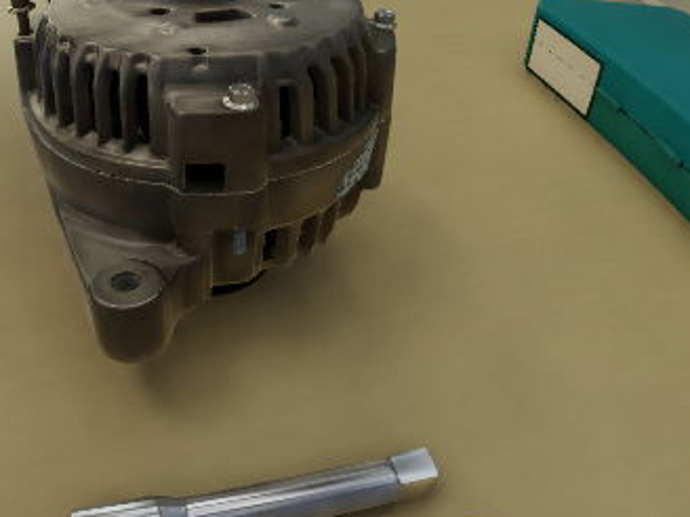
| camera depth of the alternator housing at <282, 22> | 237 mm |
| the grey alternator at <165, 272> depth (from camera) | 243 mm |
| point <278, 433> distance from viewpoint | 268 mm |
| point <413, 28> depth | 576 mm |
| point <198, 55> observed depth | 219 mm |
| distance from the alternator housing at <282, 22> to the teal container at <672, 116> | 276 mm |
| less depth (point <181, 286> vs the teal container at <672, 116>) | point <181, 286> |
